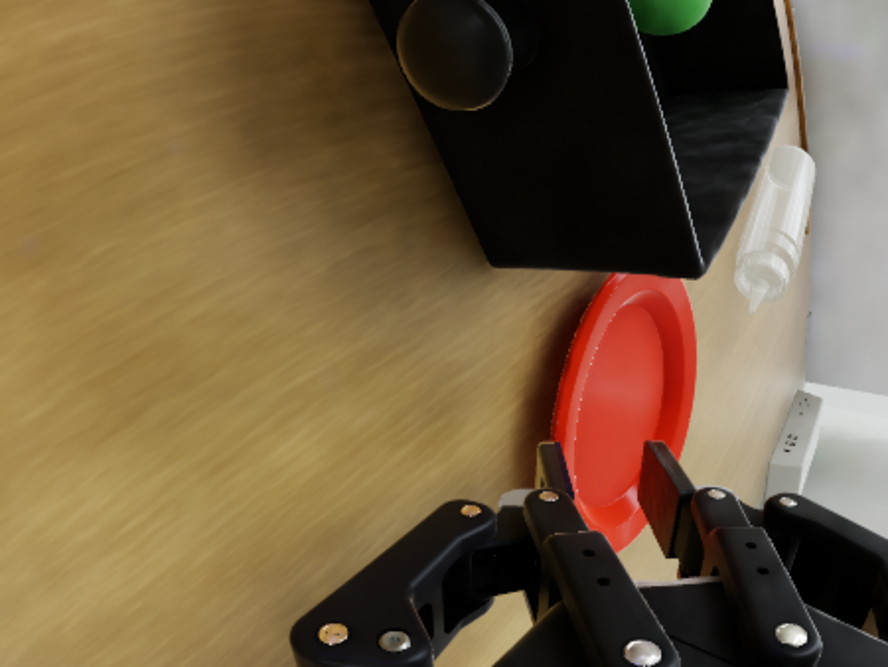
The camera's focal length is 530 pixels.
Input: Find: distance between gripper tips and the squeeze bottle seen at column 788, row 204. No need to be exact.
Output: Something like 30cm.
Input: Where is point column 689, row 468 relative to my fingertips, in my own frame? No need to be exact.
Output: Shift 10cm to the right, 8cm down and 16cm forward.
Input: Relative to my fingertips, how far to the side is point column 752, row 54? No need to be exact.
Output: It comes to 8cm to the right.
Input: Calculate the tool-frame translation, excluding approach, that aligns the gripper with point column 628, row 281. No need to be exact.
Output: Move 2cm to the right and 6cm up to align with point column 628, row 281.
Input: Along the approach direction, how far is point column 628, row 281 past the fingertips? No need to be exact.
Output: 4cm more.
Input: What forward advance puts the fingertips level with point column 752, row 54? No need to be exact.
Output: 7cm along the approach axis.
